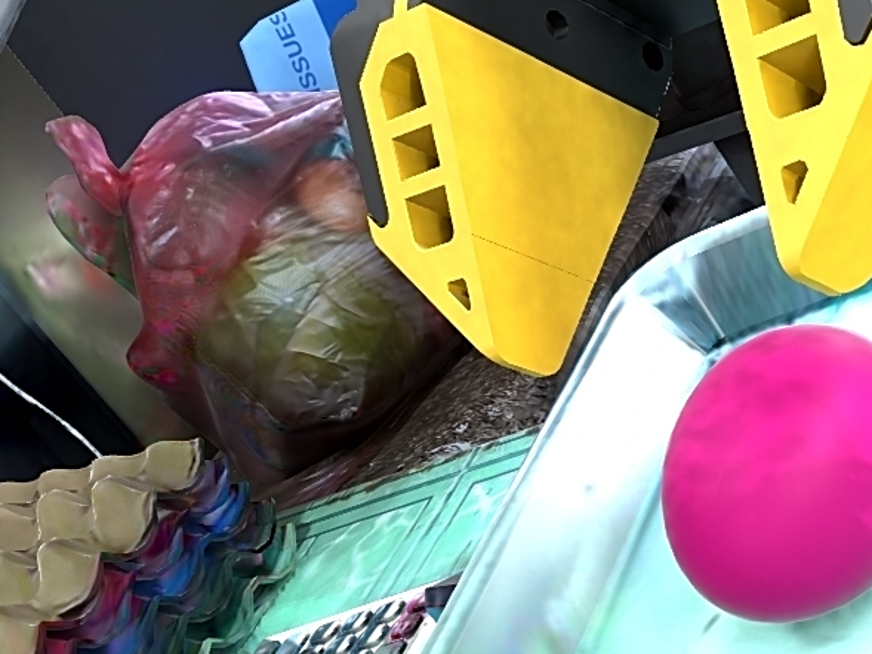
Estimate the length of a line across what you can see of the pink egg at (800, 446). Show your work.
Physical size ~ 4.8 cm
Edge pixels: (800, 324), (800, 621)
Apparent size = 621 - 324 = 297 px
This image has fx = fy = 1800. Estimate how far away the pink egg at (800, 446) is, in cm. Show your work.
Depth = focal length * physical size / apparent size = 1800 * 4.8 / 297 = 29.1 cm
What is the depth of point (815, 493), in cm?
27.8
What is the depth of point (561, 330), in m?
0.314
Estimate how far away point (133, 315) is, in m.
1.396
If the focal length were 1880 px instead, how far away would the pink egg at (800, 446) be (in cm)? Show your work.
Depth = focal length * physical size / apparent size = 1880 * 4.8 / 297 = 30.4 cm
